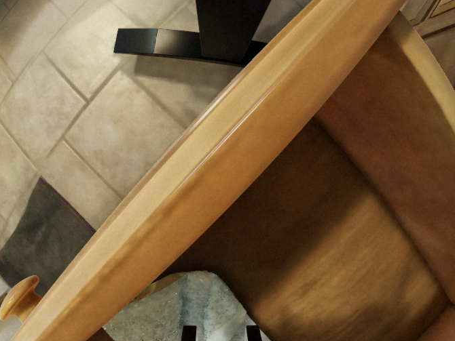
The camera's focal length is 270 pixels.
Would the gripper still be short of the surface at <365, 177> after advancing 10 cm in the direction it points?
No.
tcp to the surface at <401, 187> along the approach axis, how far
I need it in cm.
3.1 cm ahead.
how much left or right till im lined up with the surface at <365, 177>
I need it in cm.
That's 12.0 cm to the right.
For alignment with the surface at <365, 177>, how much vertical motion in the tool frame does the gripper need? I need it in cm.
You need 7.5 cm up.
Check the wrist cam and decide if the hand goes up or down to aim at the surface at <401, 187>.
Up.
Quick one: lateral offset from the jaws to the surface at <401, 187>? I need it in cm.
Around 11.9 cm to the right.
